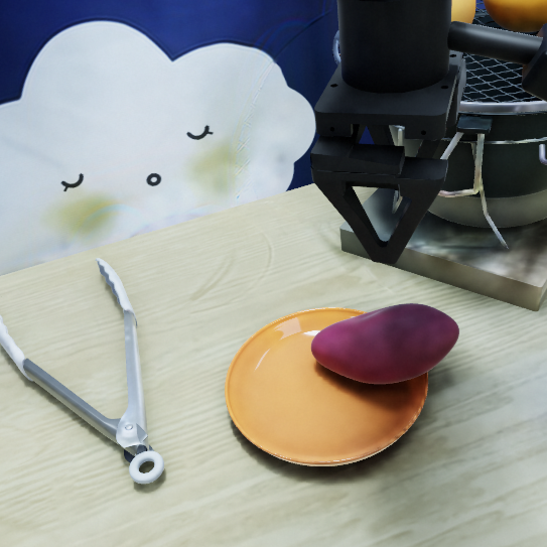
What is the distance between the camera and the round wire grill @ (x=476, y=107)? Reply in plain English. The camera is 43.2 cm from the round wire grill @ (x=476, y=107).
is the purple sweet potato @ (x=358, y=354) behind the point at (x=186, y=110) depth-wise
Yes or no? no
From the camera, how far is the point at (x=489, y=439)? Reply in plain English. The depth is 44.0 cm.
